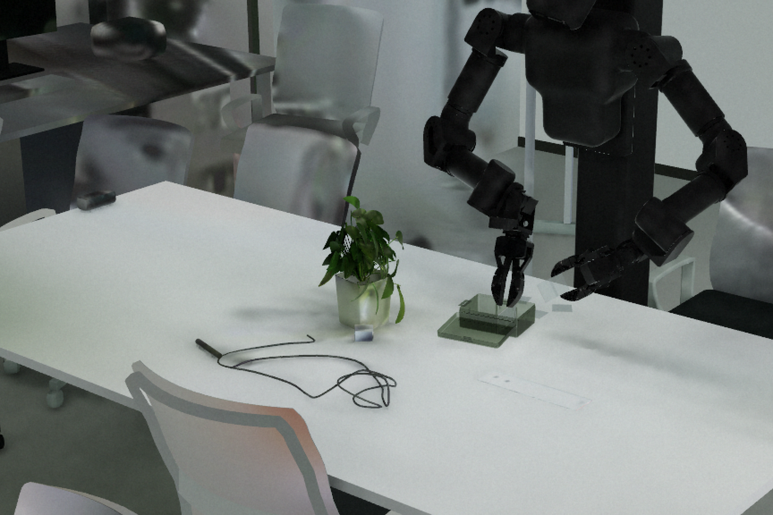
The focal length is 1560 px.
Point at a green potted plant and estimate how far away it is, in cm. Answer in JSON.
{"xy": [361, 288], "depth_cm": 375.1}
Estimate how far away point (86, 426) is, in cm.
499.8
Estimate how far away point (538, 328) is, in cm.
381.8
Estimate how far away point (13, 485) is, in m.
4.627
